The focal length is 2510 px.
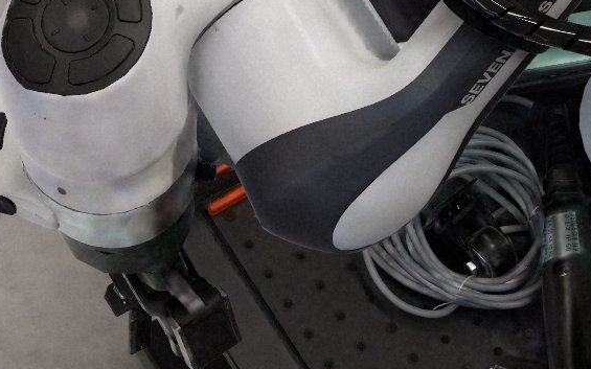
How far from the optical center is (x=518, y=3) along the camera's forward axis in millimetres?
1083

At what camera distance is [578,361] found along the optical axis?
1586mm

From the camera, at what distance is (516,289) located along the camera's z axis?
5.552ft

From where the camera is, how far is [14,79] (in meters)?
1.129

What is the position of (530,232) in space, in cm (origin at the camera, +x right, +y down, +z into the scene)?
(15.9, 3.3, 170.6)

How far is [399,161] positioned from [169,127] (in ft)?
0.374

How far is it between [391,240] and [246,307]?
0.355 ft

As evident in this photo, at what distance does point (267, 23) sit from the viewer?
1150mm

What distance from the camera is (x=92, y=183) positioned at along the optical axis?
3.904 ft

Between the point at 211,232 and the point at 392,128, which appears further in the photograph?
the point at 211,232

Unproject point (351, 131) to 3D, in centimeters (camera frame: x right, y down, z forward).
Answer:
(2.5, -2.4, 112.4)

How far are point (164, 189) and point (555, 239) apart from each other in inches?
19.57

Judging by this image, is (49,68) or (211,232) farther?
(211,232)

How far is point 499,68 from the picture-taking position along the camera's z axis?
3.688ft

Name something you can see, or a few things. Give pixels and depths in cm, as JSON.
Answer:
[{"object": "coiled grey cable", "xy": [522, 181], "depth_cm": 170.9}]

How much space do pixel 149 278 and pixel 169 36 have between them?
231 mm

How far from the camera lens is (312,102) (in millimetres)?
1135
